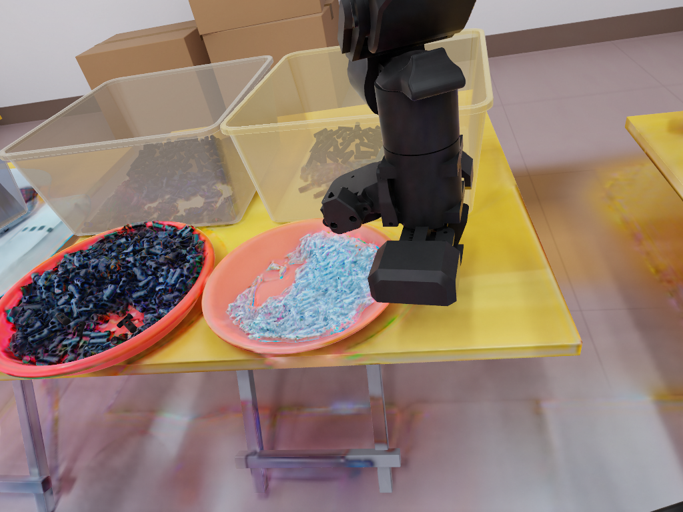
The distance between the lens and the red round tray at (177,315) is four hundred fifty-three millimetres.
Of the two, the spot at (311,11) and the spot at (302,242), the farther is the spot at (311,11).
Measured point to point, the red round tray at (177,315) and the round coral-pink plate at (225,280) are sixty-five millimetres apart.
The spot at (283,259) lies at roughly five hundred thirty-two millimetres from the camera.
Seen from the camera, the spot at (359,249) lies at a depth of four hundred ninety-seven millimetres.
